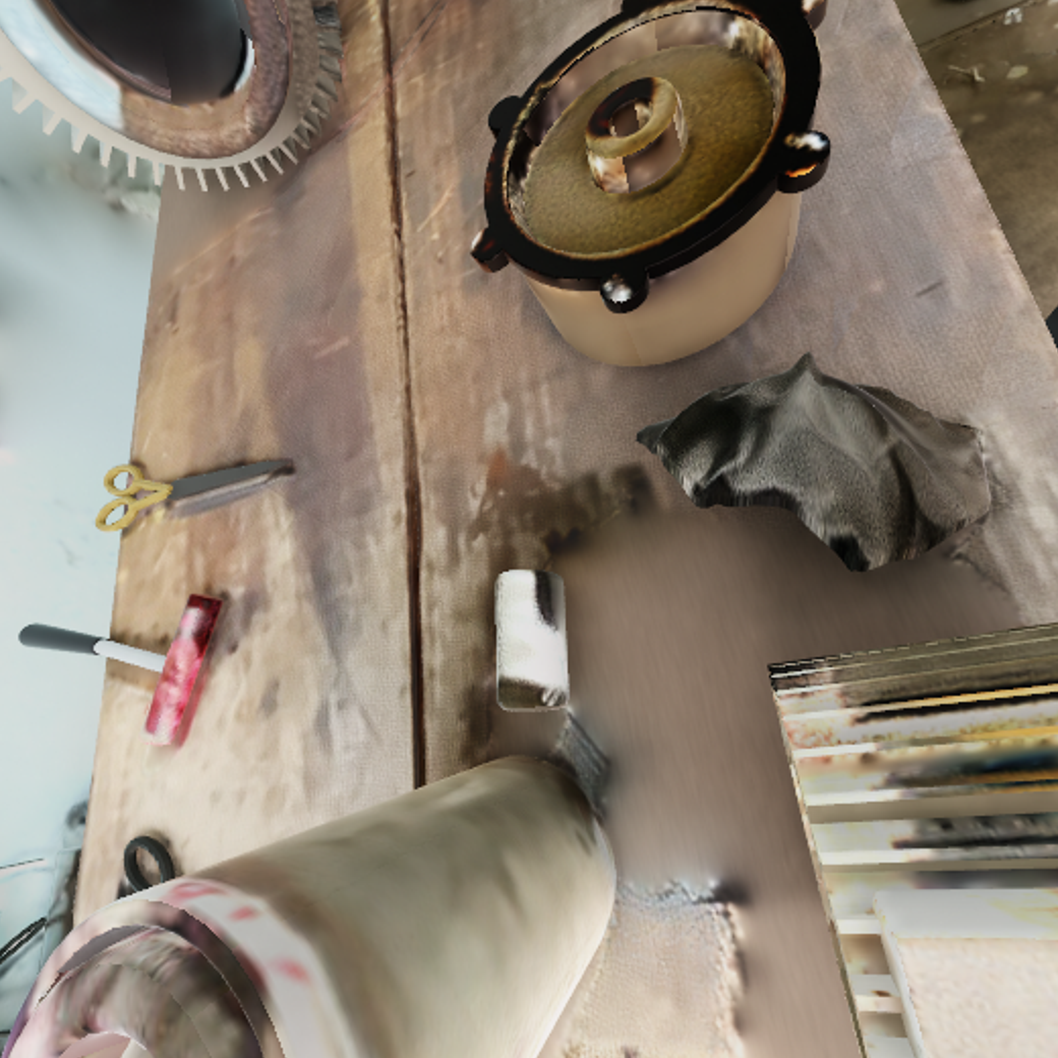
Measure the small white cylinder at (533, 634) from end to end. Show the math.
True size ≈ 8.1 cm
Edge pixels: (533, 569), (533, 711)
Apparent size = 711 − 569 = 142 px
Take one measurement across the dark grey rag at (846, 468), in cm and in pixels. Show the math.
True size ≈ 14.9 cm
Edge pixels: (692, 404), (972, 521)
Apparent size = √((972 − 692)² + (521 − 404)²) = 303 px
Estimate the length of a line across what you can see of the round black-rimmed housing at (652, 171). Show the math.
True size ≈ 19.0 cm
Edge pixels: (486, 171), (825, 171)
Apparent size = 825 − 486 = 339 px
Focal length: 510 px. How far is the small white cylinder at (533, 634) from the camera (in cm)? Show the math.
Depth = focal length × true size ÷ apparent size = 510 × 8.1 ÷ 142 = 29.1 cm
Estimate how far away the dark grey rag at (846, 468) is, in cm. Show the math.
Depth = focal length × true size ÷ apparent size = 510 × 14.9 ÷ 303 = 25.1 cm
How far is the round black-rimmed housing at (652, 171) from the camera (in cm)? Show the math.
Depth = focal length × true size ÷ apparent size = 510 × 19.0 ÷ 339 = 28.6 cm
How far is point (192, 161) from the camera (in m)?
0.520
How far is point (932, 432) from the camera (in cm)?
26.5
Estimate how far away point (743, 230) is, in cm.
26.0
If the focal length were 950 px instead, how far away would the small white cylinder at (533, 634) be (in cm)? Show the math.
Depth = focal length × true size ÷ apparent size = 950 × 8.1 ÷ 142 = 54.2 cm
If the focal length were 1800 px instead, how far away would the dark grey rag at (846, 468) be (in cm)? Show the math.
Depth = focal length × true size ÷ apparent size = 1800 × 14.9 ÷ 303 = 88.5 cm
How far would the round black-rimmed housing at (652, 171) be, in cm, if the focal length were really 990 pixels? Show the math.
Depth = focal length × true size ÷ apparent size = 990 × 19.0 ÷ 339 = 55.5 cm
